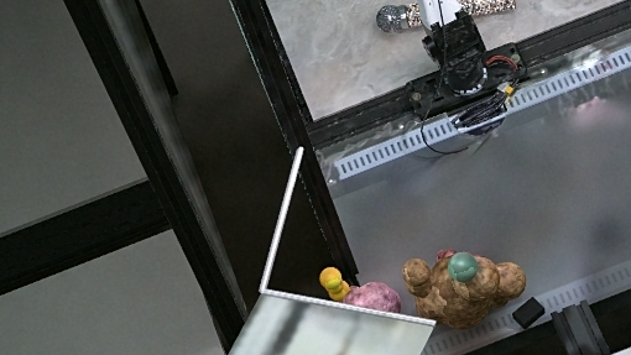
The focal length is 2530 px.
Q1. I'd like the distance from the camera to the brown plush toy at (468, 298).
A1. Roughly 388 cm.

Q2. distance from camera to the spot at (348, 328)?
A2. Roughly 359 cm.

Q3. Which is nearer to the camera, would you say: the spot at (156, 132) or the spot at (109, 118)?
A3. The spot at (156, 132).

Q4. What's the camera's distance to the spot at (556, 141)?
A4. Roughly 414 cm.

Q5. From where this photo was taken, how far away is the spot at (259, 322)?
A5. Roughly 361 cm.

Q6. Give the depth of the spot at (601, 222) relative to the camera.
A6. Roughly 405 cm.

Q7. How far away from the viewer does the spot at (502, 291) sit?
A7. Roughly 393 cm.

